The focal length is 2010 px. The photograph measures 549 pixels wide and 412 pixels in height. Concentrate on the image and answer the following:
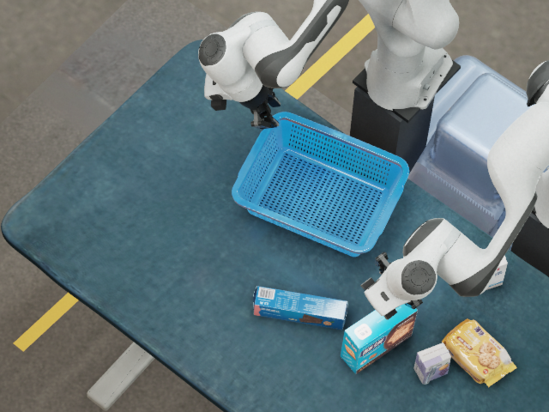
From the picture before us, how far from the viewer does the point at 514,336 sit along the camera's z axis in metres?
4.50

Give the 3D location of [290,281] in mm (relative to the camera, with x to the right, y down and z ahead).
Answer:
(36, 170, 4550)

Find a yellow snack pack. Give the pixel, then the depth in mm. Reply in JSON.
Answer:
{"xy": [468, 336], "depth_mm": 4440}

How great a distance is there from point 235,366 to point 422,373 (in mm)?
413

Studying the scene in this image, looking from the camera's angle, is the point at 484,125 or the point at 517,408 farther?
the point at 484,125

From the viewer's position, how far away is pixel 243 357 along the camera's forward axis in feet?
14.62

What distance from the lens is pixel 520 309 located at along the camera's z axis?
452.9 centimetres

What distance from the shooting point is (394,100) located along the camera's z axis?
186.72 inches

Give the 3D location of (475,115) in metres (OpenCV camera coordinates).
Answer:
(0.476, -0.214, 4.756)

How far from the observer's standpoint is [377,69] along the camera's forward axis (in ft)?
15.43

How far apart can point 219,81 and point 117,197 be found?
1.753ft

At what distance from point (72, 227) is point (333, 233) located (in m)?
0.60

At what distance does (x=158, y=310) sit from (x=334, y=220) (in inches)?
18.16

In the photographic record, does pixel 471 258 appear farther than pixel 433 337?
No

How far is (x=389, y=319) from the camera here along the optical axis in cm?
435.9

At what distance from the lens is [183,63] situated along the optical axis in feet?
15.82

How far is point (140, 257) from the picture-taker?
179.94 inches

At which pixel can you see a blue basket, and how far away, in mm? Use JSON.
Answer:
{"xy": [285, 129], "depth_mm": 4662}

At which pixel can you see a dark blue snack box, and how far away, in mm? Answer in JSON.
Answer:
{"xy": [317, 317], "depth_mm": 4460}

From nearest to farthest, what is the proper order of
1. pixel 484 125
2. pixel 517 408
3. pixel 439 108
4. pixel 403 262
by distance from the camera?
pixel 403 262, pixel 517 408, pixel 484 125, pixel 439 108
